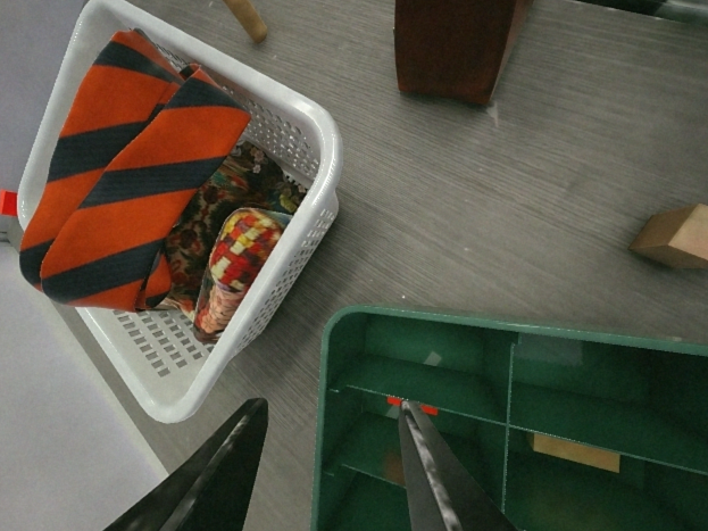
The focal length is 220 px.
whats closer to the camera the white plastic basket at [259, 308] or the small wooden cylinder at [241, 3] The white plastic basket
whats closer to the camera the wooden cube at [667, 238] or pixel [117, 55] Pixel [117, 55]
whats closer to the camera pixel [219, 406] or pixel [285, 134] Pixel [285, 134]
